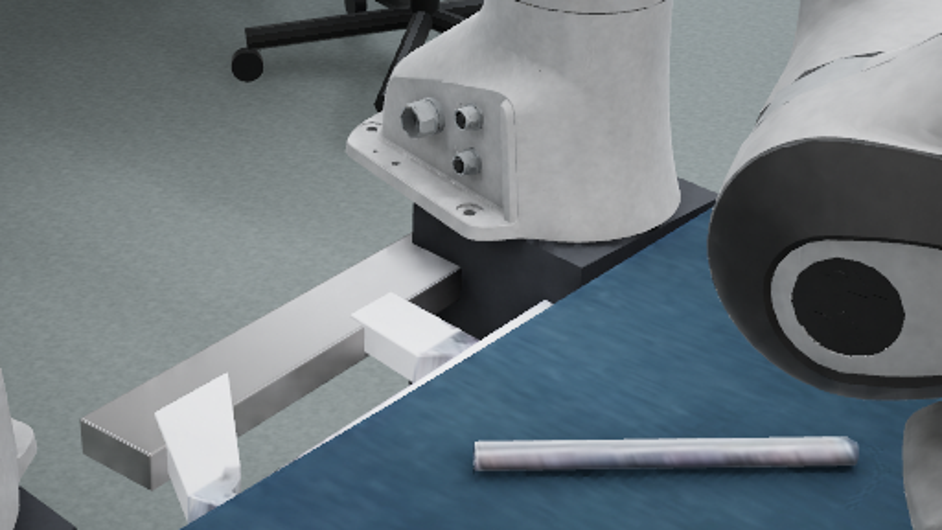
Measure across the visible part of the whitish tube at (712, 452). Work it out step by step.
True span ≈ 18.9 cm
Edge pixels: (473, 456), (859, 450)
Span in pixels = sqrt((859 - 473)^2 + (456 - 450)^2) = 386 px
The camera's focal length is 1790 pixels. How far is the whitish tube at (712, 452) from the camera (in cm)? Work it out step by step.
Depth = focal length * true span / span in pixels = 1790 * 18.9 / 386 = 87.6 cm
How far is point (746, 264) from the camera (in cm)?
51.8
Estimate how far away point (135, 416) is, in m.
0.97
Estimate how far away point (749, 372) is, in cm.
95.8
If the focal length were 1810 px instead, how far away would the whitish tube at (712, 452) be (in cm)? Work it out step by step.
Depth = focal length * true span / span in pixels = 1810 * 18.9 / 386 = 88.6 cm
